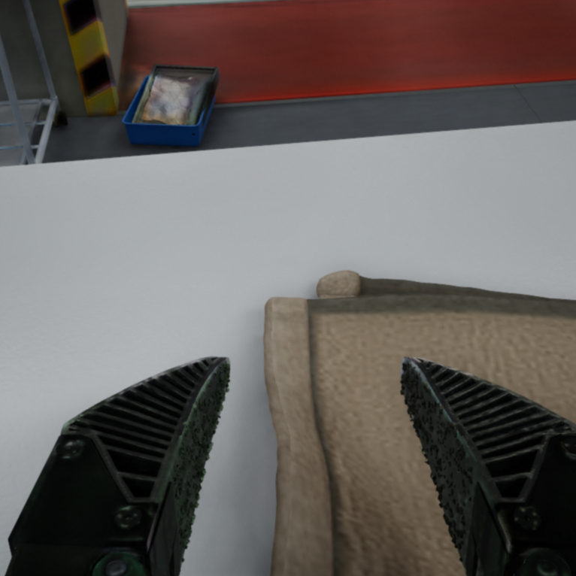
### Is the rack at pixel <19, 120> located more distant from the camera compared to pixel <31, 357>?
Yes.

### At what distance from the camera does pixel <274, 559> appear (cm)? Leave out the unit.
16.0

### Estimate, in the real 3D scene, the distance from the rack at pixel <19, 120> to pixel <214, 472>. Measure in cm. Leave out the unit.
150.1

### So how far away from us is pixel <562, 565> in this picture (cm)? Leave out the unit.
11.1

